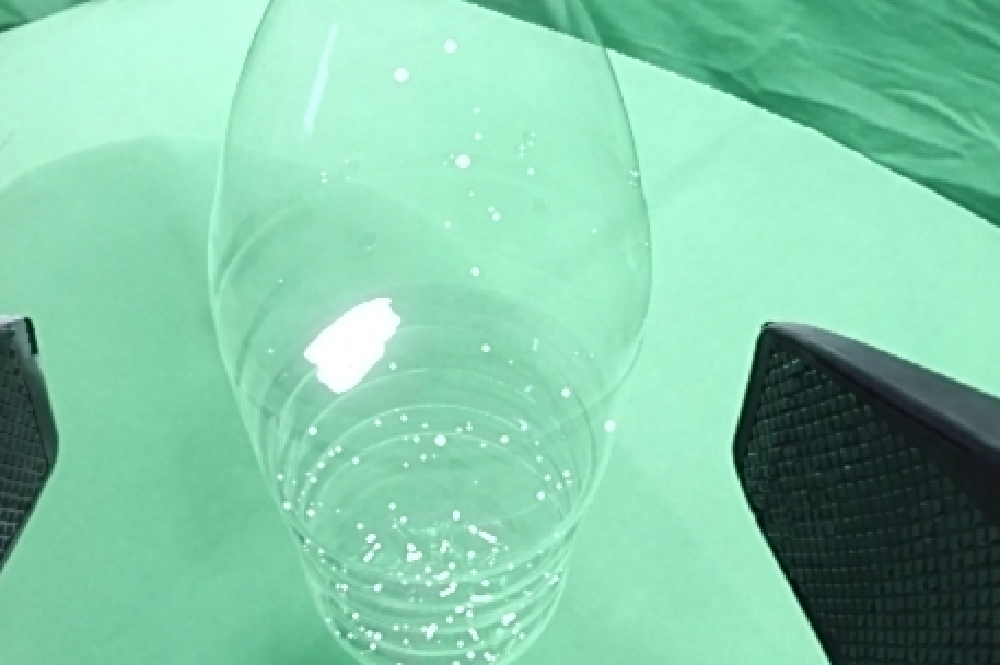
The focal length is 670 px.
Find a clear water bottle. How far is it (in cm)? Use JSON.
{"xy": [414, 53], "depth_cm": 5.4}
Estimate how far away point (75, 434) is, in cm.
19.6
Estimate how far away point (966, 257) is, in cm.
26.5
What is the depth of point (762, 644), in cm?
14.1
